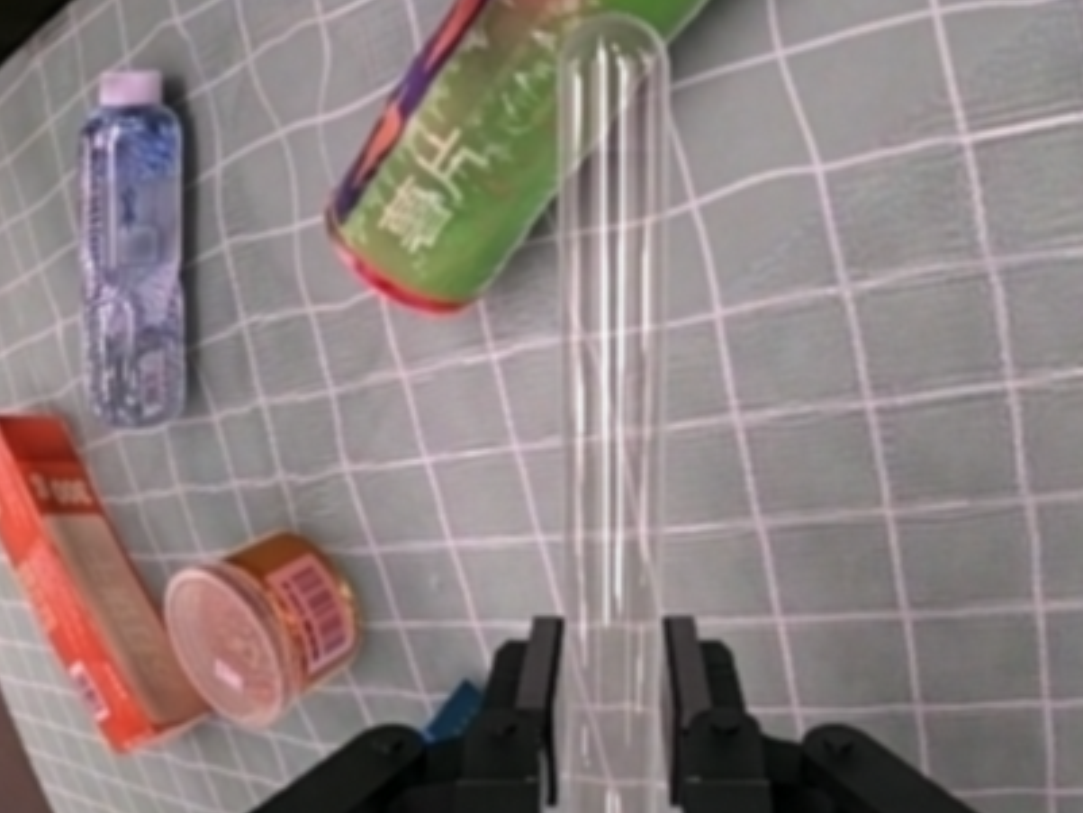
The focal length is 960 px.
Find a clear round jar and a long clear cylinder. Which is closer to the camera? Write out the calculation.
Clear round jar: at (322, 590), depth ≈ 42.6 cm
Long clear cylinder: at (617, 187), depth ≈ 15.3 cm
Depths: 15.3 < 42.6
Answer: long clear cylinder
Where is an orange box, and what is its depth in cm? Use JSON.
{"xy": [144, 671], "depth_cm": 51.6}
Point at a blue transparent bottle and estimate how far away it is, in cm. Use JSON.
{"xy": [130, 295], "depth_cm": 40.9}
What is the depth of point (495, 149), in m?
0.279
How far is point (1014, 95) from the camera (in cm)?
26.0
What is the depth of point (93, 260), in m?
0.400
